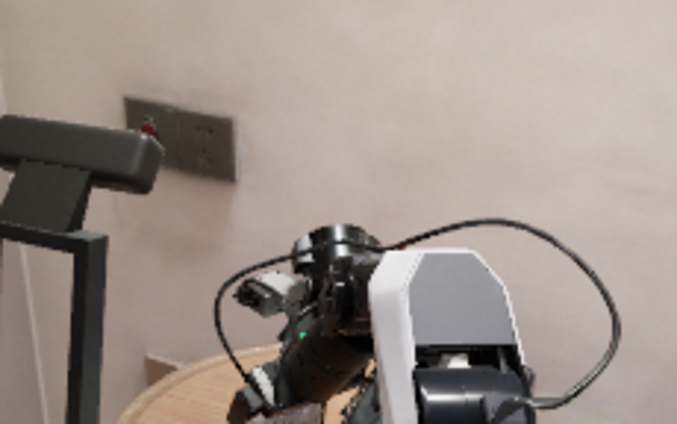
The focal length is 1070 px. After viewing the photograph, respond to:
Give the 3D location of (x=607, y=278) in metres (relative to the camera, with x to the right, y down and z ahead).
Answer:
(0.283, 0.071, 1.179)

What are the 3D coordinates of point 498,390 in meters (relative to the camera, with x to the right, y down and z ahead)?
(0.096, 0.108, 0.661)

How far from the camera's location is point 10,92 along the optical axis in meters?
1.499

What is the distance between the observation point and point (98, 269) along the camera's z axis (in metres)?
0.586

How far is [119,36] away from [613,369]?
0.723 metres

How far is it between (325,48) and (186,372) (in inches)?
15.78

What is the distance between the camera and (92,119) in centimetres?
144.2

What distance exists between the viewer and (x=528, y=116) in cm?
115.2

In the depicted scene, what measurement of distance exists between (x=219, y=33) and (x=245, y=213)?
23.5cm

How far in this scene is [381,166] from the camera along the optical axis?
1.257 m

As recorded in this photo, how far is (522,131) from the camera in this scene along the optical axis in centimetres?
116.1

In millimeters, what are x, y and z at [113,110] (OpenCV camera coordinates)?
(-303, -137, 1419)

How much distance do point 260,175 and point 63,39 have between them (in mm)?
338

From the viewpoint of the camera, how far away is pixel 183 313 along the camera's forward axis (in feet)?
4.911

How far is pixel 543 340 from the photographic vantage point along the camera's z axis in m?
1.243

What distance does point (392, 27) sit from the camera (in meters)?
1.185

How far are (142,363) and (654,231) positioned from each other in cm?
78.2
